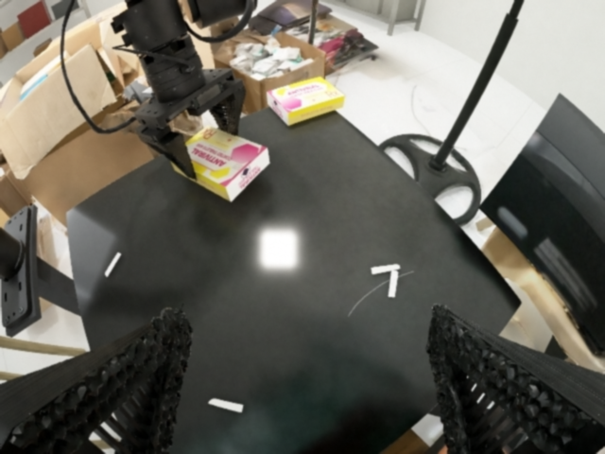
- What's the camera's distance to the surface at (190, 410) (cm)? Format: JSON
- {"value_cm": 21.1}
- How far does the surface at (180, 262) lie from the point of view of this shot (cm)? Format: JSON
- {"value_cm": 29.0}
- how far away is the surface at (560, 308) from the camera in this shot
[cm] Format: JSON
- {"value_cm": 28.2}
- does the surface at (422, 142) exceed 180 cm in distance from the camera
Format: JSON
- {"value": false}
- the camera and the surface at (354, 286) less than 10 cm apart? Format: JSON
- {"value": false}
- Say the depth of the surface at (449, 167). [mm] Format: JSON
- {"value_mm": 866}
